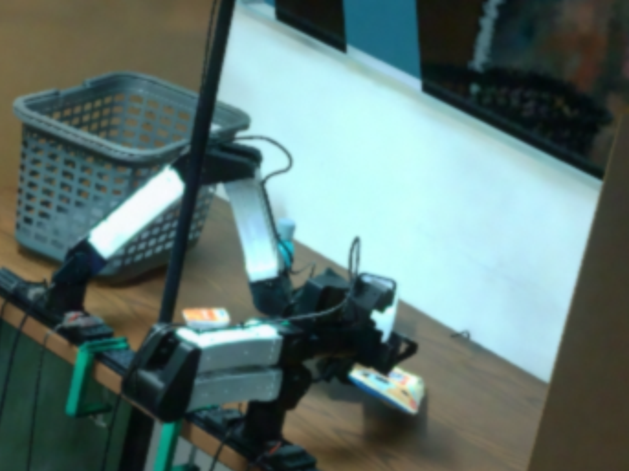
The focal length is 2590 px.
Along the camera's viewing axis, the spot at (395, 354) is 4.10 meters out.
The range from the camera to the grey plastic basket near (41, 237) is 4.69 meters.
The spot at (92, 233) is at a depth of 4.30 meters.
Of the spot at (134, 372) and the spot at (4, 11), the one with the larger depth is the spot at (4, 11).
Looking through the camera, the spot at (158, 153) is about 4.48 meters away.
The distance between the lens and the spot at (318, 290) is 4.01 meters.
